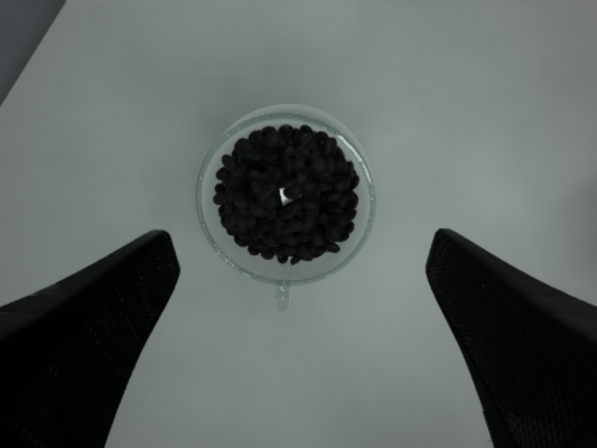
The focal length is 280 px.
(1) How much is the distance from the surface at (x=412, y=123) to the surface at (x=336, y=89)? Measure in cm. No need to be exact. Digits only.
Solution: 6
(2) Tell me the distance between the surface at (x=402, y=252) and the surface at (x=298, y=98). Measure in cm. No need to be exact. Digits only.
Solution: 14
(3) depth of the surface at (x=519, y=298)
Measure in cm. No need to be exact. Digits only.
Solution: 6
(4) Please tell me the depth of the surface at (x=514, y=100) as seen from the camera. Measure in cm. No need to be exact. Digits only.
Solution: 18
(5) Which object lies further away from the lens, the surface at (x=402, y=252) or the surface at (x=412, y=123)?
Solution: surface at (x=402, y=252)
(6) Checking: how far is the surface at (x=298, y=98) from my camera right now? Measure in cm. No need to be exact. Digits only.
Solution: 19
